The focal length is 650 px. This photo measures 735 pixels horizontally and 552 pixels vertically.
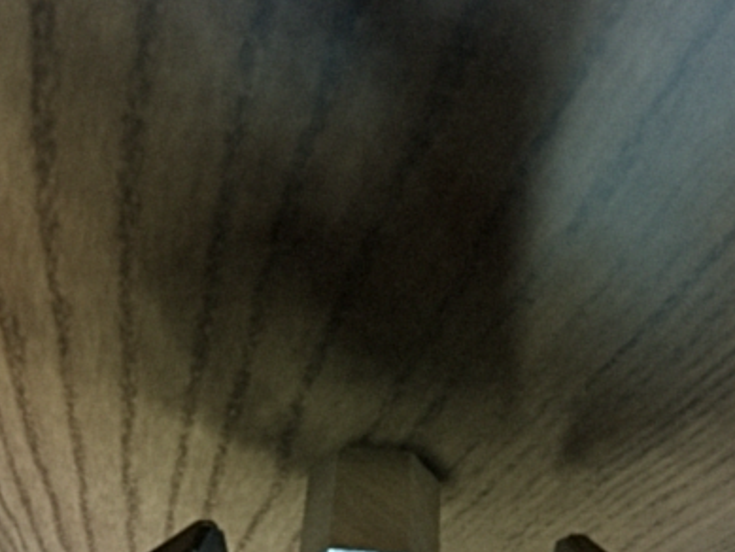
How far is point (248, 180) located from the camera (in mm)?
73

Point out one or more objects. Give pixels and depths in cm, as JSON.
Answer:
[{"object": "nut", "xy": [384, 549], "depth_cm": 9.6}]

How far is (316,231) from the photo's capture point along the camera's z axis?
0.078 metres

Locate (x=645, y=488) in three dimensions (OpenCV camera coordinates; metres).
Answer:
(0.056, 0.041, 0.116)

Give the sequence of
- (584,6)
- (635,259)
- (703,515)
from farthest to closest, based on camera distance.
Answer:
1. (703,515)
2. (635,259)
3. (584,6)

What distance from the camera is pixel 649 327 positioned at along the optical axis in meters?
0.085

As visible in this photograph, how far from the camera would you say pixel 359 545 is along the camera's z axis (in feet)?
0.316

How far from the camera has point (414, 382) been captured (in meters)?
0.097

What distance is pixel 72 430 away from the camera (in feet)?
0.374

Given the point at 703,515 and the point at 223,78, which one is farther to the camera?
the point at 703,515

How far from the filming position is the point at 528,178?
0.071m

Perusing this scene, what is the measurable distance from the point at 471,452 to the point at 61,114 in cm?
8.5

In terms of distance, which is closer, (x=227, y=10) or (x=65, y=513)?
(x=227, y=10)

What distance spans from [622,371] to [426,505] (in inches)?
1.64

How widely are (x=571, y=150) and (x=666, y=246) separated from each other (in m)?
0.019

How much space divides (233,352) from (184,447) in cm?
3.2

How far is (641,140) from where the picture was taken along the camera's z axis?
0.066m

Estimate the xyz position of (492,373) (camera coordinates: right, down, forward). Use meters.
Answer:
(0.019, 0.014, 0.094)
